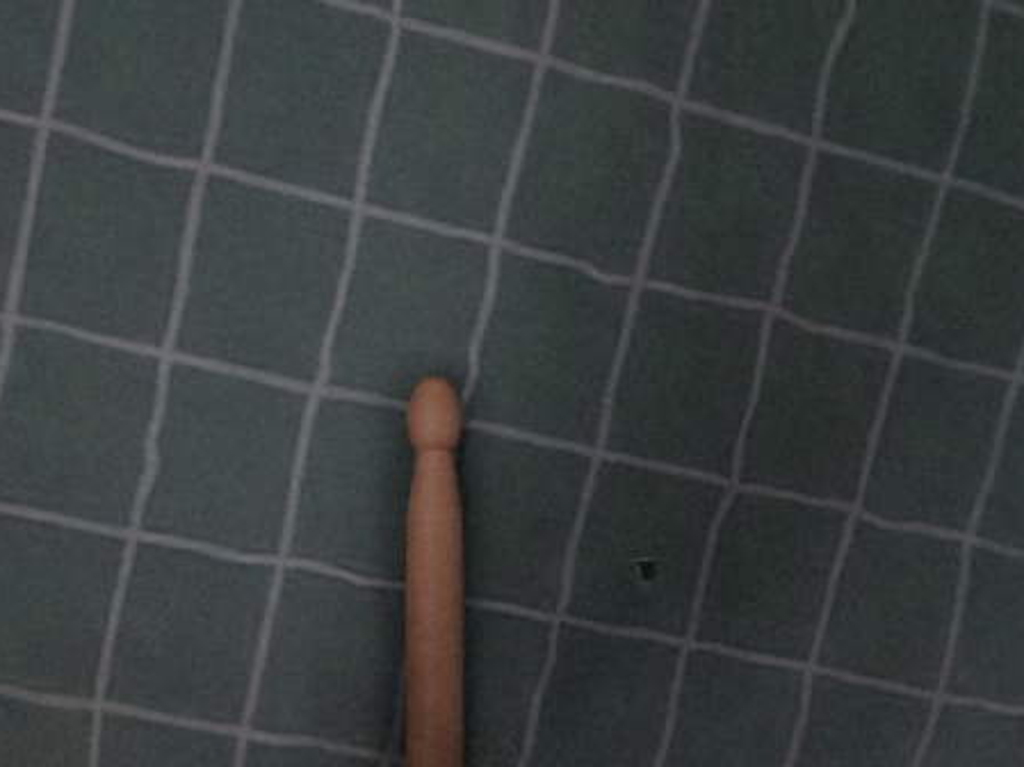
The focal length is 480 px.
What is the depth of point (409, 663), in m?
0.122
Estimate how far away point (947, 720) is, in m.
0.143
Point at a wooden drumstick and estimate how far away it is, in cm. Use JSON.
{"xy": [439, 396], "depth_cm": 11.6}
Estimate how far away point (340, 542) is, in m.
0.130
